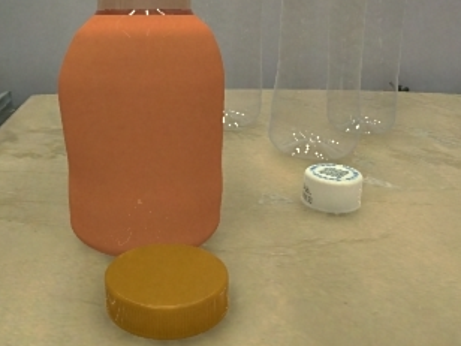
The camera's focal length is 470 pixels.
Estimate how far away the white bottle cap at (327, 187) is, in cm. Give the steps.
Actual size ≈ 2.8 cm
Edges: (303, 184), (360, 192)
Apparent size = √((360 - 303)² + (192 - 184)²) = 58 px
Distance from the camera = focal length × actual size / apparent size = 470 × 2.8 / 58 = 22.7 cm
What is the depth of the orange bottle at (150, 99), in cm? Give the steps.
Actual size ≈ 6.0 cm
Edges: (58, 99), (224, 99)
Apparent size = 224 - 58 = 166 px
Distance from the camera = focal length × actual size / apparent size = 470 × 6.0 / 166 = 17.0 cm
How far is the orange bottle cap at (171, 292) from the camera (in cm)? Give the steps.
Actual size ≈ 3.7 cm
Edges: (104, 292), (229, 292)
Apparent size = 229 - 104 = 125 px
Distance from the camera = focal length × actual size / apparent size = 470 × 3.7 / 125 = 13.9 cm
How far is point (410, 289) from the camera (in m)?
0.152
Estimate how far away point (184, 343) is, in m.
0.127
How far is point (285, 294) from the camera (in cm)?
15.2
